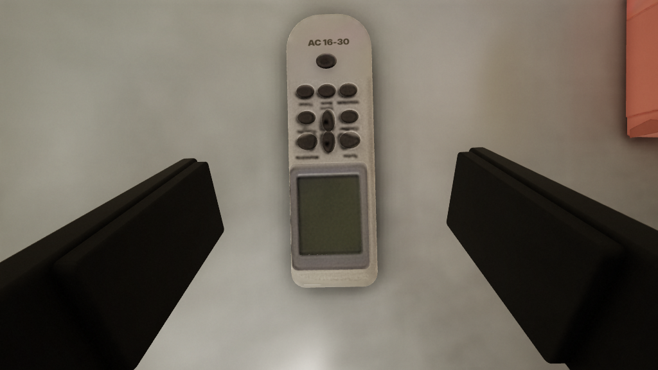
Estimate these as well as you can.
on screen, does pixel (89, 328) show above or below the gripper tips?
Below
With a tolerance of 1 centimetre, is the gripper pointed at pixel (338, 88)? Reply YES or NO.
NO
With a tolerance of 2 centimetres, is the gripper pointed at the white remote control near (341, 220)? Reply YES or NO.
NO
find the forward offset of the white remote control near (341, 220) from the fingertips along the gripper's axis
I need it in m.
Roughly 0.040 metres
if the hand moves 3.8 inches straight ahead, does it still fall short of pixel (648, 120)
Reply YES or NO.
NO
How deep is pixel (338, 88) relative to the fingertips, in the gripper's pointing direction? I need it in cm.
Roughly 6.7 centimetres
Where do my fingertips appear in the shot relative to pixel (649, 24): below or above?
Below
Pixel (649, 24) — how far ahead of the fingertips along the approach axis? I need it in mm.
Roughly 88 millimetres
